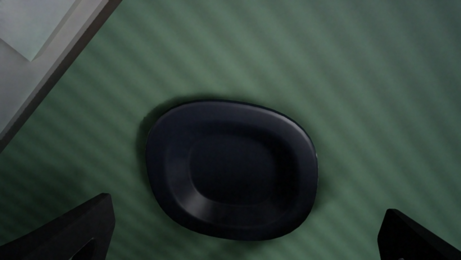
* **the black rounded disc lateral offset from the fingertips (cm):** left by 1.5
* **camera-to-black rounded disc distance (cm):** 12.5
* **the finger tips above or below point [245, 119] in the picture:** below
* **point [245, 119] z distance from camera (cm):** 11.2
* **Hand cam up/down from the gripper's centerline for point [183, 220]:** down
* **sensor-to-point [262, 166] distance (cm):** 12.8
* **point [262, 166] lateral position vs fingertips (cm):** right by 0.6
